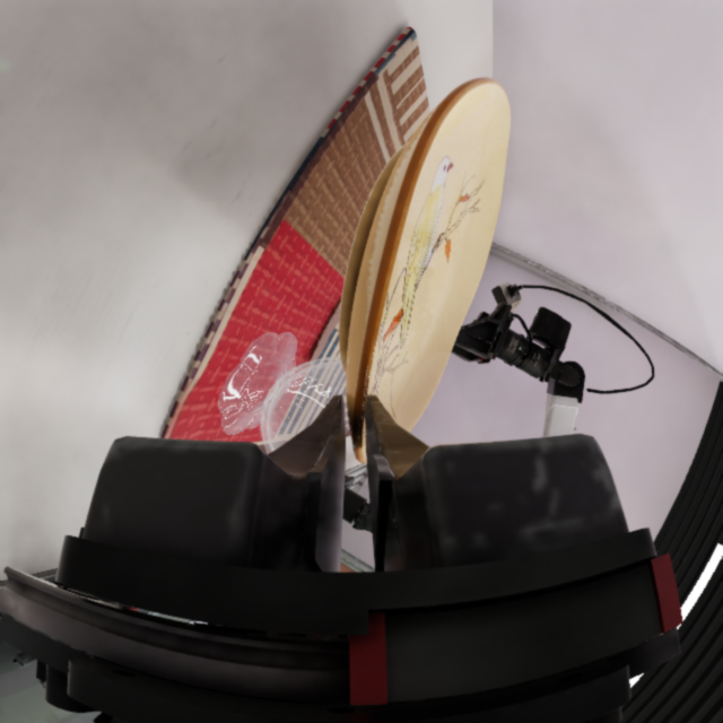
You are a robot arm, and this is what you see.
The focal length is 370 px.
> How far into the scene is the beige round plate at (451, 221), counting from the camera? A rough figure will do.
21 cm
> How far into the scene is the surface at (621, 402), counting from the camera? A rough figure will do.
90 cm
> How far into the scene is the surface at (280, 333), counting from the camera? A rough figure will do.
29 cm
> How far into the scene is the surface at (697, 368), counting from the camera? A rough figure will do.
84 cm
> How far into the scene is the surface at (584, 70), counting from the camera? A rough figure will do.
36 cm
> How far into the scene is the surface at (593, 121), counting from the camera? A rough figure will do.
44 cm
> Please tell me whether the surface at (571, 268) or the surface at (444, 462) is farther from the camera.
The surface at (571, 268)
